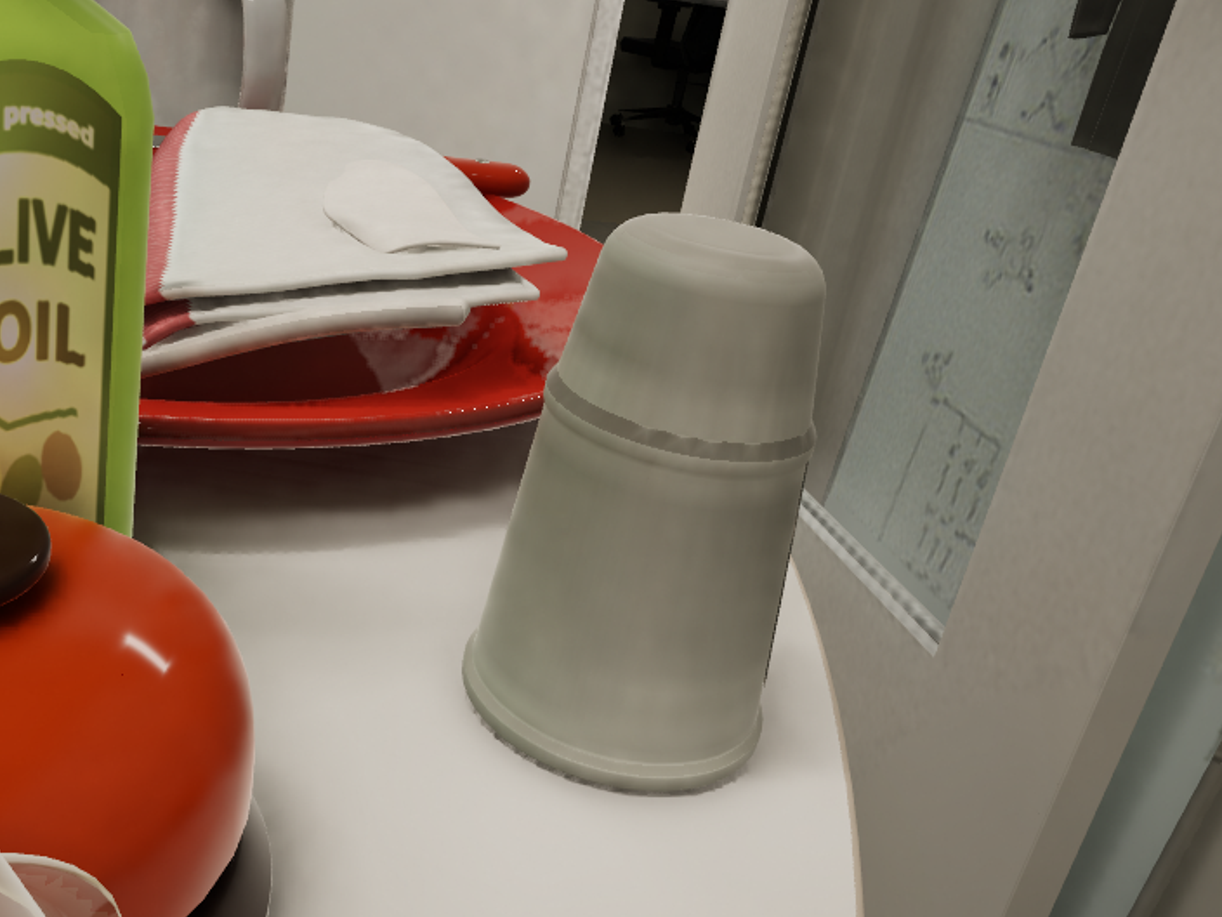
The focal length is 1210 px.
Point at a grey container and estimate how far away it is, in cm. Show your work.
Position in the image: (665, 348)
Edges: (595, 783), (702, 215)
Apparent size = sqrt((702 - 595)**2 + (783 - 215)**2) = 578 px
Physical size ~ 7.6 cm
Distance = focal length * physical size / apparent size = 1210 * 7.6 / 578 = 15.9 cm
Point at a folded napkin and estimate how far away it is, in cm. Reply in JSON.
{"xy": [379, 259], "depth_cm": 24.2}
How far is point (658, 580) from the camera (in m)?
0.154
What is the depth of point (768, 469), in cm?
15.1
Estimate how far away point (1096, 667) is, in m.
0.869
